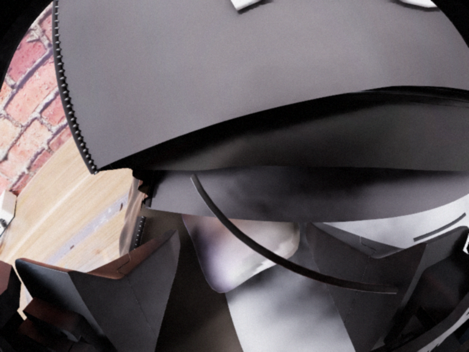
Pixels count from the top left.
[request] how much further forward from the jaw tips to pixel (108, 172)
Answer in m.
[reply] About 0.183 metres along the axis.
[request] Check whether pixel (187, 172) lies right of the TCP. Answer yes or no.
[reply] no
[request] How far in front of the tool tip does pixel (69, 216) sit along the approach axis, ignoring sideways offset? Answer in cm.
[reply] Looks like 14.8 centimetres.
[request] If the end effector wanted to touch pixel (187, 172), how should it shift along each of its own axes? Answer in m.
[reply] The TCP reaches pixel (187, 172) after a tool-frame translation of 0.029 metres to the left, 0.032 metres up and 0.012 metres forward.
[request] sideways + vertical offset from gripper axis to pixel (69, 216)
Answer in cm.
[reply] Go 26.7 centimetres to the left and 7.1 centimetres down.
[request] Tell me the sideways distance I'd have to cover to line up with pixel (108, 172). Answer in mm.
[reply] 192 millimetres to the left, more or less.
